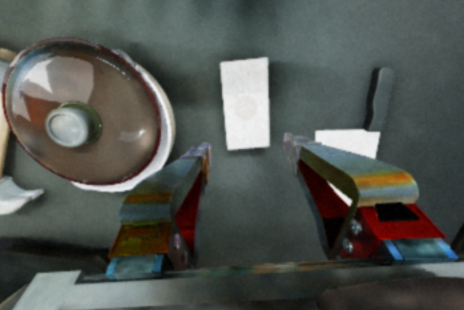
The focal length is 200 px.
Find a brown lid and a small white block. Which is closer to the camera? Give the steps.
Brown lid: pixel (71, 124), depth: about 13.5 cm
Small white block: pixel (253, 132), depth: about 17.3 cm
Compare the depths: 13.5 < 17.3
Closer to the camera: brown lid
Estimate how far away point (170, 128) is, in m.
0.162
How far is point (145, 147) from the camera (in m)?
0.162
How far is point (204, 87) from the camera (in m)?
0.183
